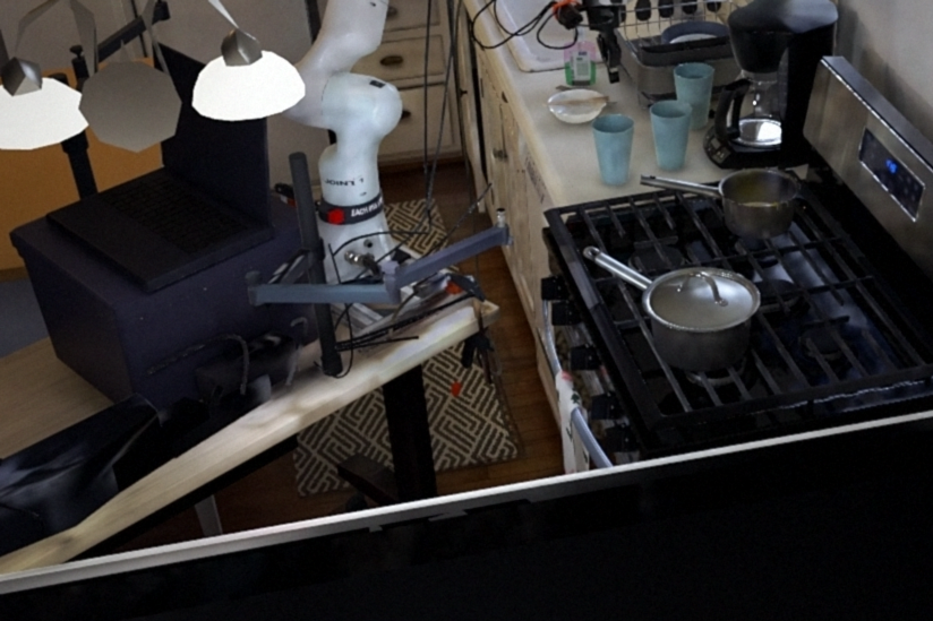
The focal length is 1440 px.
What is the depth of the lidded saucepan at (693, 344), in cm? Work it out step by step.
Physical span ≈ 15.6 cm
Edges: (654, 345), (748, 344)
Span in pixels = sqrt((748 - 654)^2 + (345 - 344)^2) = 94 px
Depth = focal length * physical span / span in pixels = 1440 * 15.6 / 94 = 239.0 cm
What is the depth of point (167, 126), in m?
1.75
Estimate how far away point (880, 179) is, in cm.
260.5
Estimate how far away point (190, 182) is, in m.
2.63
